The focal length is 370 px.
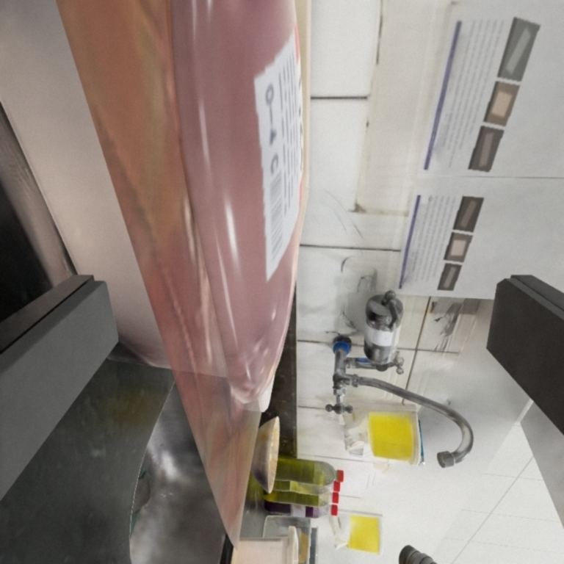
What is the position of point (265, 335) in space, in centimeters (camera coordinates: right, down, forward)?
(-0.7, 2.4, 16.3)

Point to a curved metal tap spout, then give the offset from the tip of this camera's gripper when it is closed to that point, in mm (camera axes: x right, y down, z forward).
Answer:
(458, 456), offset (265, 260, 483)

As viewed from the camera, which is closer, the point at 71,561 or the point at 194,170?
the point at 194,170

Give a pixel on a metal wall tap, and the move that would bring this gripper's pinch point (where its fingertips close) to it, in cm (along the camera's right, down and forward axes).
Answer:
(342, 376), offset (11.3, 17.7, 63.3)

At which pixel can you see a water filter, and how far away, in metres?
(381, 327), 0.646 metres

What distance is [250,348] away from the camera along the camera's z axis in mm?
156

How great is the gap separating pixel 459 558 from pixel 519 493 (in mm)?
574

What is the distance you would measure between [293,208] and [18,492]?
213mm

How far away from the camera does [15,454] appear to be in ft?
0.156

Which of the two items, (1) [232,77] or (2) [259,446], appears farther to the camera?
(2) [259,446]

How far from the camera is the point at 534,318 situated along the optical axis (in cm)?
6.2

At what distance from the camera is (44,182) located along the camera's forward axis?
0.195 metres

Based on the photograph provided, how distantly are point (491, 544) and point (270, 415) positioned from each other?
1.029m

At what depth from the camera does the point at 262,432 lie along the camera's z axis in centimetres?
83.7

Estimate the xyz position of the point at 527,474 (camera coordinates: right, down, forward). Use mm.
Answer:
(669, 525, 997)

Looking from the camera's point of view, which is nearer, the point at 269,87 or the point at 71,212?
the point at 269,87

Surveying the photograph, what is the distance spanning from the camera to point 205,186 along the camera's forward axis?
10.5 centimetres

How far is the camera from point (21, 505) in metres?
0.203

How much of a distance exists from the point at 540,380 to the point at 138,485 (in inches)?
31.09

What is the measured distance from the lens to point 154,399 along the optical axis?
35.7 cm
